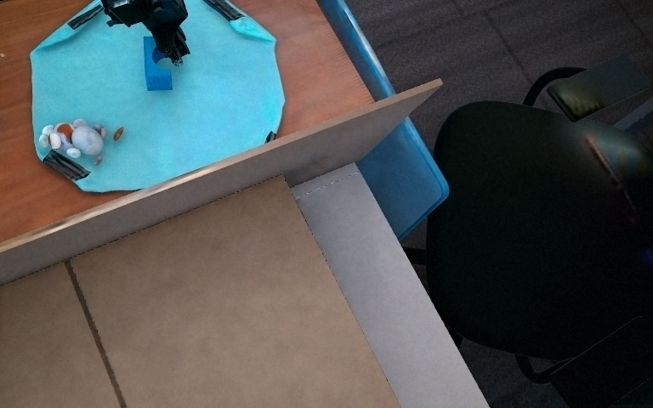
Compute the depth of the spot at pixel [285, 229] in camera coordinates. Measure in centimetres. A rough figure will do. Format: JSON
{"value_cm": 63}
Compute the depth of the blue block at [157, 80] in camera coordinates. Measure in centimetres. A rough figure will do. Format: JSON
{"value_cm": 66}
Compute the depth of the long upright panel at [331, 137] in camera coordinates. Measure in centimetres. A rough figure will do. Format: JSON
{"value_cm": 58}
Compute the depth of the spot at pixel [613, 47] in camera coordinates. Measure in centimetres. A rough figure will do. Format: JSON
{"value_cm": 182}
